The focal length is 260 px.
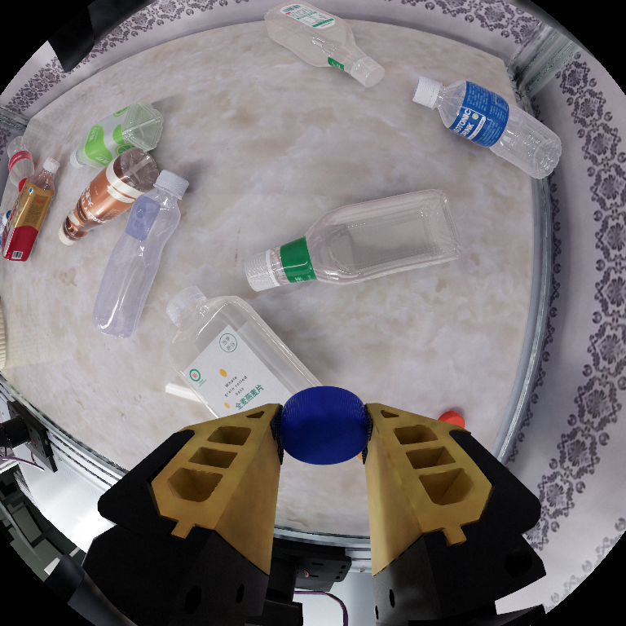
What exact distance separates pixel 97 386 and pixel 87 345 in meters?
0.059

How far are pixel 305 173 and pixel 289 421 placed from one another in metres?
0.223

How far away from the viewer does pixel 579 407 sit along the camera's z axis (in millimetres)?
171

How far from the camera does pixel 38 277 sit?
0.270 metres

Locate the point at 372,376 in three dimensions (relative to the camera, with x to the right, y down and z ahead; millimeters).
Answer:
(55, 59, 234)

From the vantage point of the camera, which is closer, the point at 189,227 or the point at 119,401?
the point at 189,227

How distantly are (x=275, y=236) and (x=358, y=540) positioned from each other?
1.292 ft

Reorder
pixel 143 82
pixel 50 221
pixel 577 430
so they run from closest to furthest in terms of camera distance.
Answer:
pixel 577 430
pixel 143 82
pixel 50 221

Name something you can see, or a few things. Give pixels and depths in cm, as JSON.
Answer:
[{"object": "brown plastic bottle", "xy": [106, 196], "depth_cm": 19.0}, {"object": "clear bluish plastic bottle", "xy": [119, 289], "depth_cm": 19.8}, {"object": "red gold plastic bottle", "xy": [44, 189], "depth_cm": 22.6}]

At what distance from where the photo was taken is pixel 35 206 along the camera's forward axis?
0.738 ft

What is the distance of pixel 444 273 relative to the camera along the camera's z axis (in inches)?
8.71

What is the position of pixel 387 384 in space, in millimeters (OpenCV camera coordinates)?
(70, 67, 233)

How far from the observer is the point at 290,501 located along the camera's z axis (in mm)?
253

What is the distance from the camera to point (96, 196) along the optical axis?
0.187 m

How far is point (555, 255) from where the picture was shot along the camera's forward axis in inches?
9.59

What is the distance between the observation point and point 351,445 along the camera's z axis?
8.0 cm

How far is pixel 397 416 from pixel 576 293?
32.5 cm
